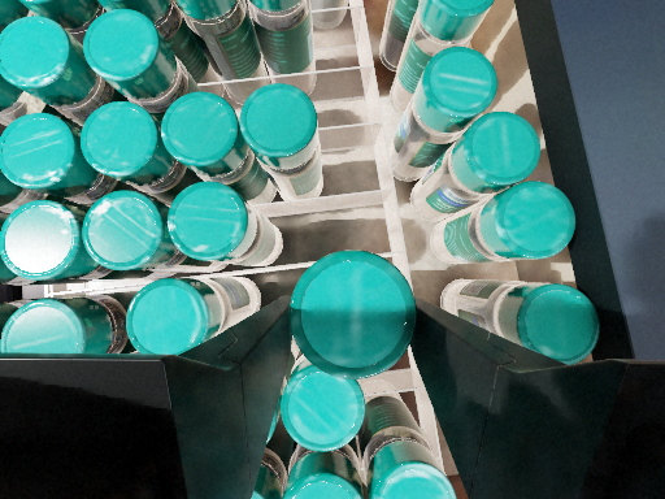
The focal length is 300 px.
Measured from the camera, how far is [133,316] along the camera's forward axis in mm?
148

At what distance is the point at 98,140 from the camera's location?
0.16 m

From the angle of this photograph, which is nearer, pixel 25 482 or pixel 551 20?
pixel 25 482

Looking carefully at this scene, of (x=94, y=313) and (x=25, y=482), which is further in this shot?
(x=94, y=313)

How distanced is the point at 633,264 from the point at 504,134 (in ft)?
0.28

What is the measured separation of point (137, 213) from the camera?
0.15m

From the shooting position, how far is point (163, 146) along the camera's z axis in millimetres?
163

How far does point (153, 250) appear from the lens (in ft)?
0.49

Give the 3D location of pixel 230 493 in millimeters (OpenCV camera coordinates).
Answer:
(-20, 47, 57)

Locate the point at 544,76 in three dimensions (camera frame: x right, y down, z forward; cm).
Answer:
(11.5, -9.4, 16.2)

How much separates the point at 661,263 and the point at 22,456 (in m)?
0.22

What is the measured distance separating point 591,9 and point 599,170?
83mm

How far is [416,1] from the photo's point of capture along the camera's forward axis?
8.26 inches

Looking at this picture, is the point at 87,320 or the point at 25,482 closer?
the point at 25,482

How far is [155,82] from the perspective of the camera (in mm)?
170

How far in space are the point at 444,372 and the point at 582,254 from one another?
12.9 centimetres

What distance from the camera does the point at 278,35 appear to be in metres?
0.20
